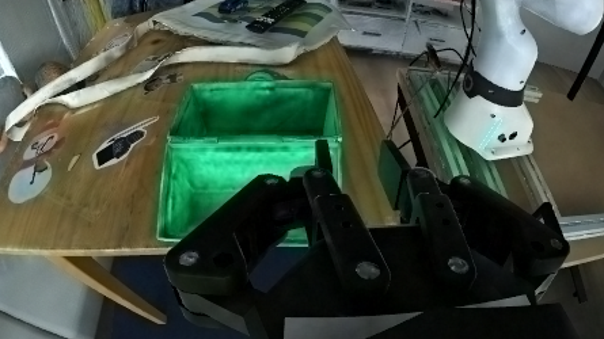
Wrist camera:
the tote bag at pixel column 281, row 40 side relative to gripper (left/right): Left
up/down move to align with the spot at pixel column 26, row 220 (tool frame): 0.09 metres down
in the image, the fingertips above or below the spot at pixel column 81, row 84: Below
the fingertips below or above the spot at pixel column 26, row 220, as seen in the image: Above
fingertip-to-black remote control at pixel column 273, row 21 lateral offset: 0.08 metres left
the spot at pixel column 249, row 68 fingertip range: 0.28 metres
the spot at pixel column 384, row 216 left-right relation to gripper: Right
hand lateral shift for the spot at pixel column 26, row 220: 0.33 metres left
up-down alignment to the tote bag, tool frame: 0.04 metres up
